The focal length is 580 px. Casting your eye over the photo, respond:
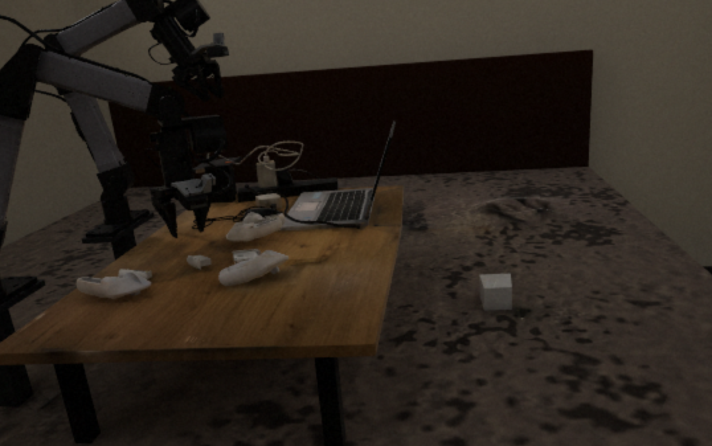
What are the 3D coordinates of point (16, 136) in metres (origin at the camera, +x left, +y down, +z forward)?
(0.574, -0.146, 0.993)

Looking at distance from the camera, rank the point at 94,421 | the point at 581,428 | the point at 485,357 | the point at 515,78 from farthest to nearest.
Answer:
the point at 515,78 > the point at 485,357 > the point at 94,421 > the point at 581,428

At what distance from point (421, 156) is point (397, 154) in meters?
0.11

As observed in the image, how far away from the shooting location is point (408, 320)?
131.7 cm

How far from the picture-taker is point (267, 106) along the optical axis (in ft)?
8.94

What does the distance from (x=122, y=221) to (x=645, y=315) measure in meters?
1.25

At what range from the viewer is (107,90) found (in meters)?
1.03

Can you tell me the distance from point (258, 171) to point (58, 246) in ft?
3.00

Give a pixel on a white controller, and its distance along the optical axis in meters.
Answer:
[237, 274], 1.048 meters

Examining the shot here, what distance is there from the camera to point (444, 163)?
269.1cm

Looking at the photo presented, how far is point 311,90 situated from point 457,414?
77.75 inches

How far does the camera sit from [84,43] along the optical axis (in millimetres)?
1337

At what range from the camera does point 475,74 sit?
2552mm

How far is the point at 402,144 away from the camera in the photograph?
2.69 metres

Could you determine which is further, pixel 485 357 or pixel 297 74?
pixel 297 74

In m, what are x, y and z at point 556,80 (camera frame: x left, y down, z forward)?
(-0.874, -0.623, 2.512)

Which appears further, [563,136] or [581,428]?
[563,136]

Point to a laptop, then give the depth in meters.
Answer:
[348, 212], 1.420 meters

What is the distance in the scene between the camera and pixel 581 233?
178.3 centimetres
